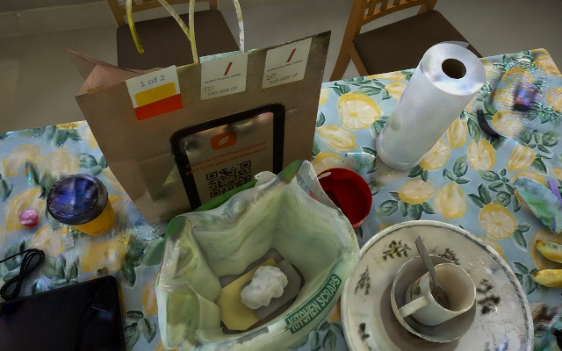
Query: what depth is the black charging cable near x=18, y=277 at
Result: 78.2 centimetres, roughly.
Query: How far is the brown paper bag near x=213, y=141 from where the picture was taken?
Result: Roughly 71.3 centimetres.
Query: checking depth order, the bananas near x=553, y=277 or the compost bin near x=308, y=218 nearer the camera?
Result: The closer one is the compost bin.
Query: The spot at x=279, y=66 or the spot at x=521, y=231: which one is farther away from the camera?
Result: The spot at x=521, y=231 is deeper.
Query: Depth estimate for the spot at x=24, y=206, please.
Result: About 85.0 centimetres.
